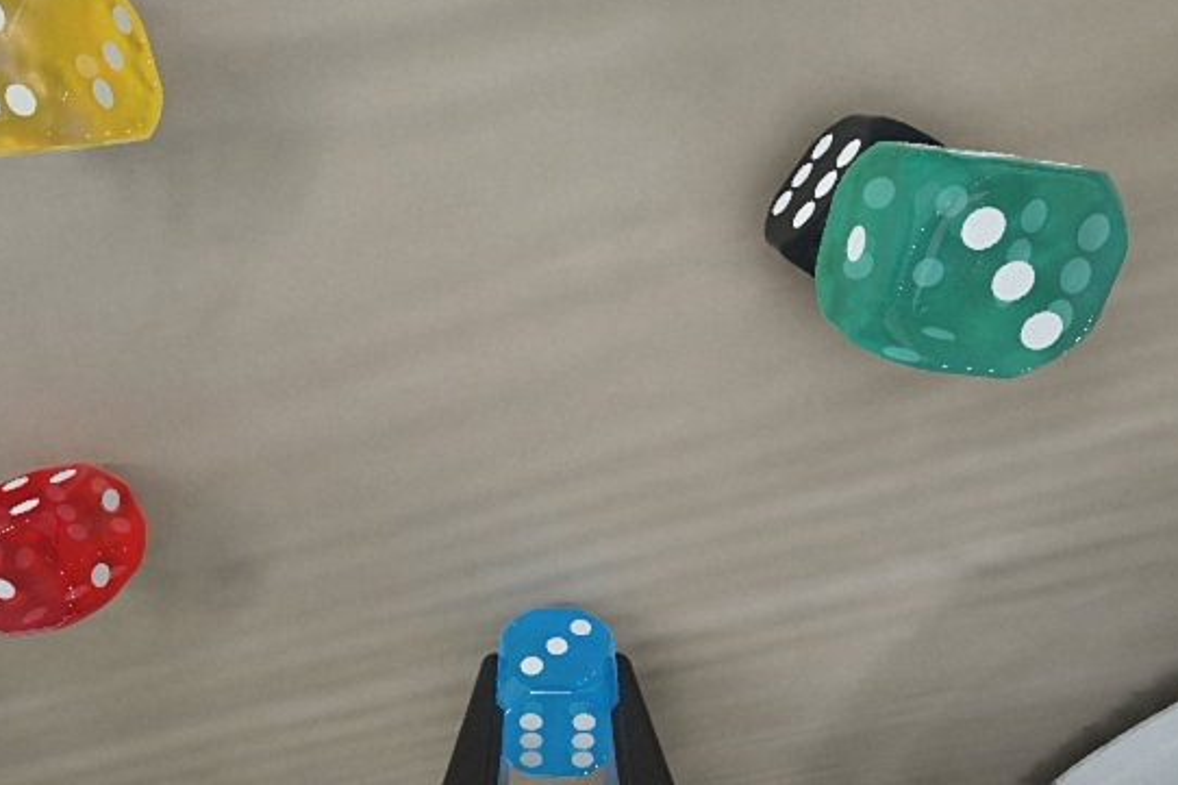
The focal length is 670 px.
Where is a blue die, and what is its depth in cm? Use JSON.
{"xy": [570, 683], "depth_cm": 7.5}
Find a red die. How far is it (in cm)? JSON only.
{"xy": [72, 564], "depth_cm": 7.1}
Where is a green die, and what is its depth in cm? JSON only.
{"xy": [961, 227], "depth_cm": 4.0}
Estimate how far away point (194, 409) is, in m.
0.078
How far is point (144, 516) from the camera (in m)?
0.083
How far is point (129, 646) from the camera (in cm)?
9.2
